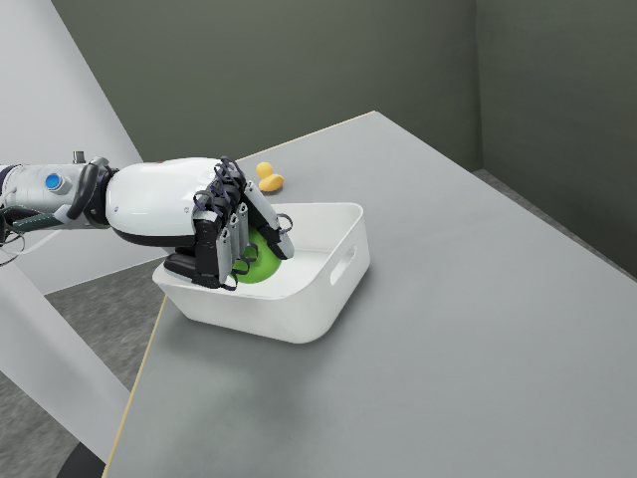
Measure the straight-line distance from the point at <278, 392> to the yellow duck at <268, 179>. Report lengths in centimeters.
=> 60.1
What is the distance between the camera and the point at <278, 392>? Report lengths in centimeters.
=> 42.8
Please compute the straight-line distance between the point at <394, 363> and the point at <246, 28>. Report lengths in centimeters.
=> 189.4
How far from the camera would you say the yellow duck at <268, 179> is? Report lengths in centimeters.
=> 92.8
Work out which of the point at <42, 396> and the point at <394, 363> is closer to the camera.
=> point at <394, 363>
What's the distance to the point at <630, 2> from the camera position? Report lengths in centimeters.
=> 103.0
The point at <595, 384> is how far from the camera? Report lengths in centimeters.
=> 33.2
